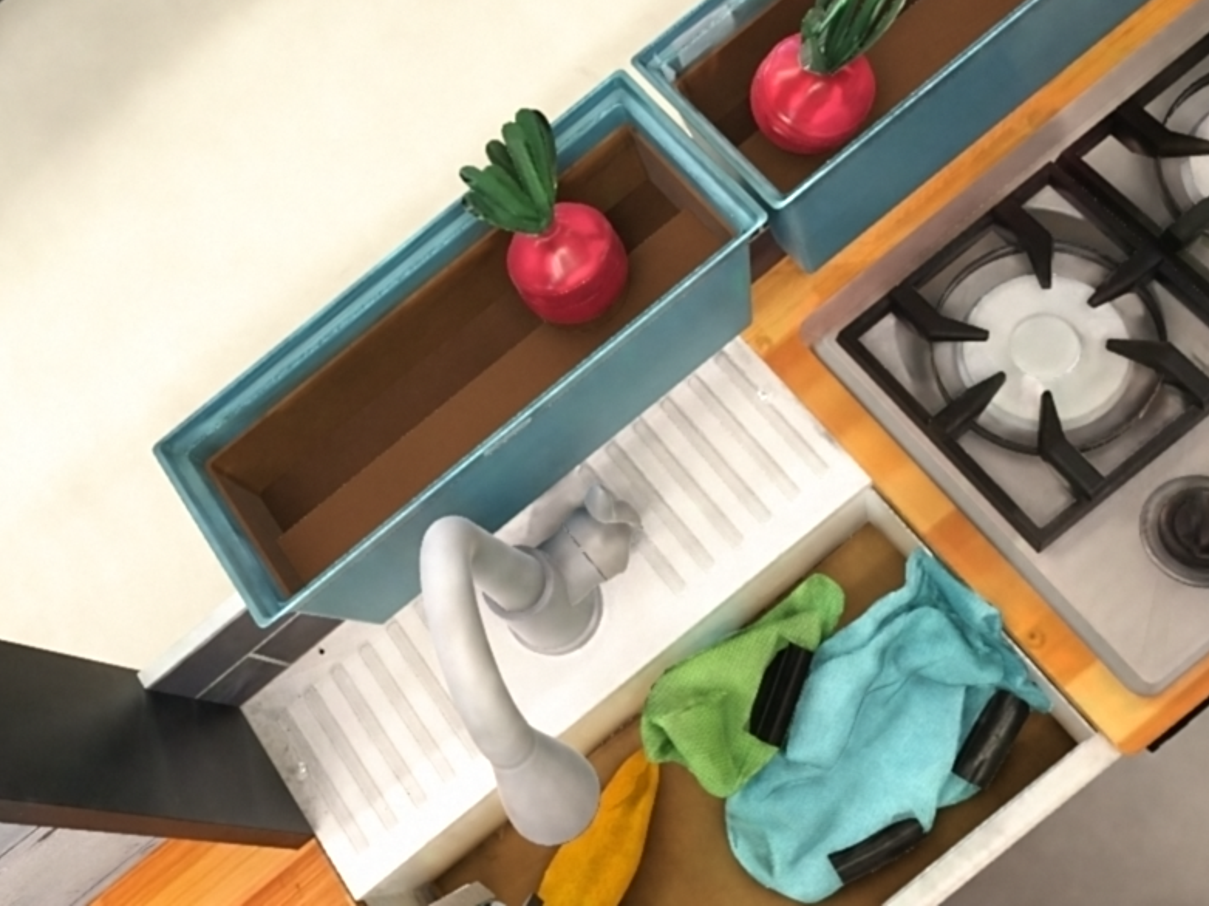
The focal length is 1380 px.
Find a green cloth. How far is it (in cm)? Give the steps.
Position in the image: (741, 708)
Opposite edges: (667, 762), (843, 602)
Apparent size = √((843 − 667)² + (762 − 602)²) = 238 px
Real size ≈ 11.7 cm
Depth = focal length × real size ÷ apparent size = 1380 × 11.7 ÷ 238 = 67.8 cm
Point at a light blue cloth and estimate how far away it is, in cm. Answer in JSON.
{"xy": [891, 718], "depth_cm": 68.6}
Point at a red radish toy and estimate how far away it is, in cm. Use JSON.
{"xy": [563, 237], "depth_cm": 57.8}
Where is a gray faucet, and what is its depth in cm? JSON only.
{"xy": [544, 804], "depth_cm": 51.3}
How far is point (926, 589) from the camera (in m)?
0.685
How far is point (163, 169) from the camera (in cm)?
157.2
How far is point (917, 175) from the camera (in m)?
0.651
